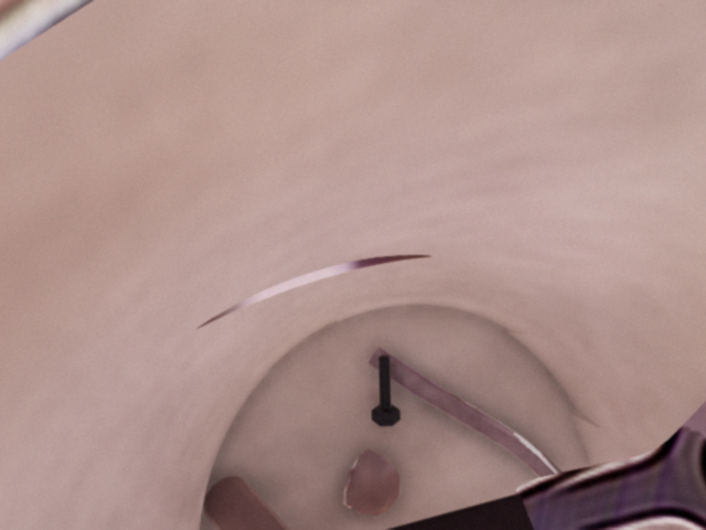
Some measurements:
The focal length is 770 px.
Compute the depth of the spot at (212, 84) in camera coordinates. (Unit: mm) Just the number.
=> 115
How far off is the dark grey bolt at (387, 417) from whoever took this picture? (Unit: mm) Just the number.
=> 388
Give me the range from the camera to the spot at (451, 356). (Unit: mm) Just the number.
=> 424
